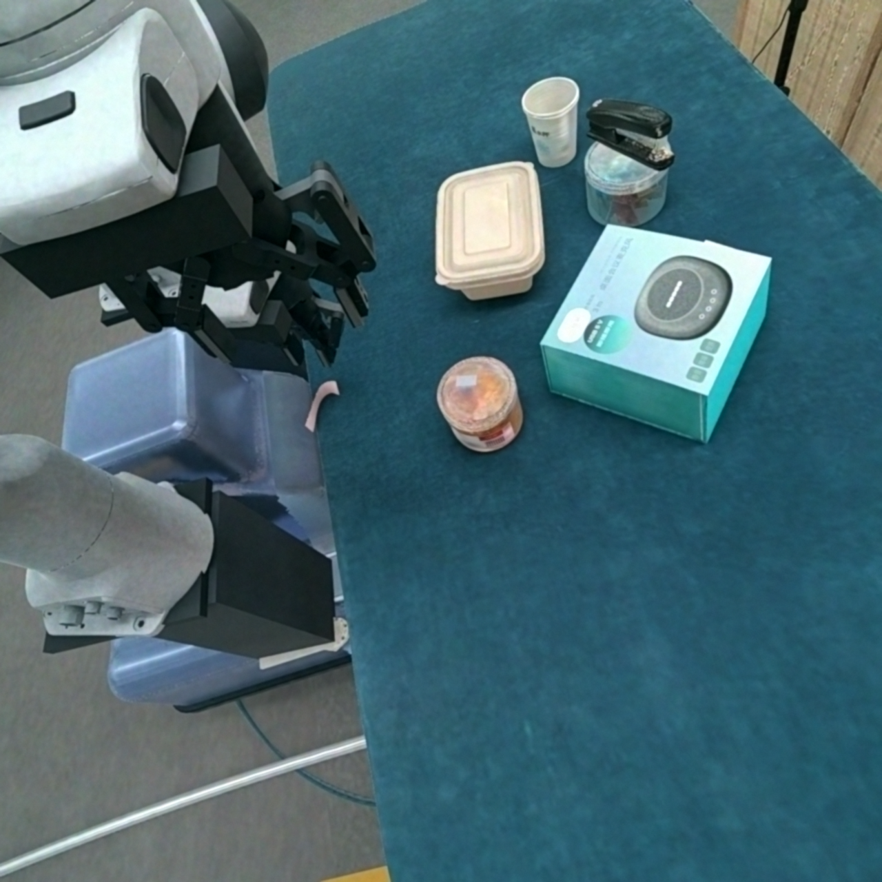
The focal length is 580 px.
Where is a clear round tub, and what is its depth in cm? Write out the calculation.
Location: (623, 204)
Opposite edges: (587, 205), (665, 196)
Apparent size = √((665 - 587)² + (205 - 196)²) = 79 px
Actual size ≈ 9.3 cm
Distance = focal length · actual size / apparent size = 580 · 9.3 / 79 = 68.3 cm
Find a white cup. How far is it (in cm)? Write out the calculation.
Location: (551, 108)
Opposite edges: (528, 122), (576, 122)
Apparent size = 576 - 528 = 48 px
Actual size ≈ 6.4 cm
Distance = focal length · actual size / apparent size = 580 · 6.4 / 48 = 77.3 cm
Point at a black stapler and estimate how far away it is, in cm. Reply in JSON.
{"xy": [619, 125], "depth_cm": 65.8}
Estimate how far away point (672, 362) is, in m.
0.522
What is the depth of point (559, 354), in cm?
57.4
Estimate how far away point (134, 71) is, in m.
0.194
